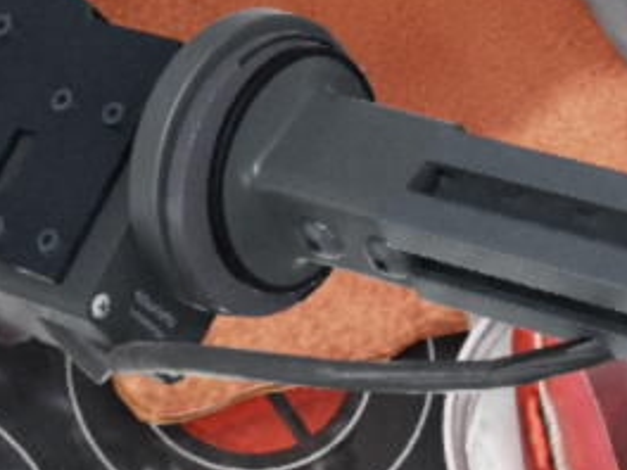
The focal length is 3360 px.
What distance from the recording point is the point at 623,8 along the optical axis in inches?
34.72

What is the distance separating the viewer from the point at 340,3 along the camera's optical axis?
86.1 cm

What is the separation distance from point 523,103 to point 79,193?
1.101ft

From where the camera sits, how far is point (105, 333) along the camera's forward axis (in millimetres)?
530

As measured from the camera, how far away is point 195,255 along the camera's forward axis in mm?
527

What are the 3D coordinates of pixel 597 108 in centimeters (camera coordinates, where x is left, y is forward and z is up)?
(-7.3, 86.4, 3.3)

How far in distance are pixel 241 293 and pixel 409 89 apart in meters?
0.319

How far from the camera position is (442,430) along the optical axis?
32.36 inches

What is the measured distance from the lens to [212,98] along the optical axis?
0.522 m

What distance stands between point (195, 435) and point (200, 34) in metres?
0.299

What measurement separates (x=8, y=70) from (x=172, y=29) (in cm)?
30.0

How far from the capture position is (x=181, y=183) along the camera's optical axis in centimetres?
52.1

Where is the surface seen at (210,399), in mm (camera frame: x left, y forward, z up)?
(25, 811, -40)

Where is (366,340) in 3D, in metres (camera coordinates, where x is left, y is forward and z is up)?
(-0.013, 0.819, -0.026)

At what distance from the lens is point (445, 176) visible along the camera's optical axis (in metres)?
0.517

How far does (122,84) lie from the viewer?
541mm
